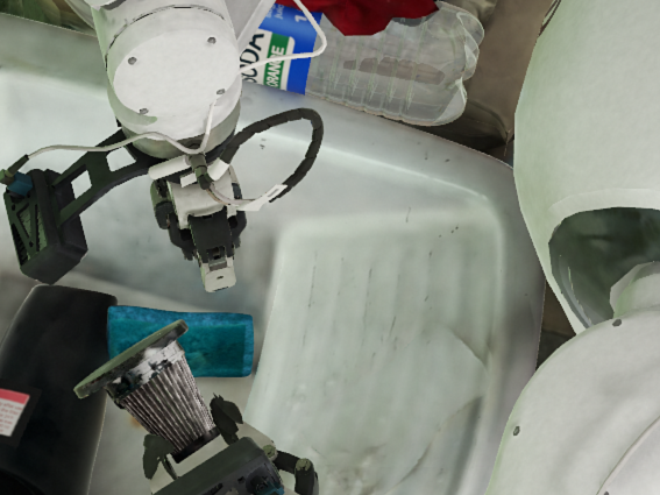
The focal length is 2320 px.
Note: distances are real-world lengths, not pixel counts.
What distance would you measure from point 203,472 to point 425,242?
0.405m

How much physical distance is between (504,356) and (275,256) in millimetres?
266

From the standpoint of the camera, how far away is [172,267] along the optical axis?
1818 millimetres

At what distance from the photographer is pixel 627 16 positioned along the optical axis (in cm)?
110.1

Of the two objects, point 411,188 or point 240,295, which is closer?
point 411,188

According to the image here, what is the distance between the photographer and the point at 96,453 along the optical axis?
179.0 centimetres

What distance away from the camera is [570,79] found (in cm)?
111.8

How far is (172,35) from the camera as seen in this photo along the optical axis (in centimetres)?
129.4

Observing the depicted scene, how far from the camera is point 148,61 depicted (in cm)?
130.3

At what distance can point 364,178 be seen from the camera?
1.647 m

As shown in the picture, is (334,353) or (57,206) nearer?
(57,206)

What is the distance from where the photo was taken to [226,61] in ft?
4.335

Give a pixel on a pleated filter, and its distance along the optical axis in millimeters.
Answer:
[181, 417], 1416 millimeters

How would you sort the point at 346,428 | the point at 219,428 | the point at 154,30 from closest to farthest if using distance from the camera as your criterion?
the point at 154,30
the point at 219,428
the point at 346,428

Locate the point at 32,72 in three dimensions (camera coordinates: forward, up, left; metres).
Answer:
(1.670, 0.126, 0.215)

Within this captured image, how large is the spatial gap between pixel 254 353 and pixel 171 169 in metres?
0.485

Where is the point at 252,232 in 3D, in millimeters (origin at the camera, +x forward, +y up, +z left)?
(1744, 11, 59)

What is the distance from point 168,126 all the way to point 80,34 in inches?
13.25
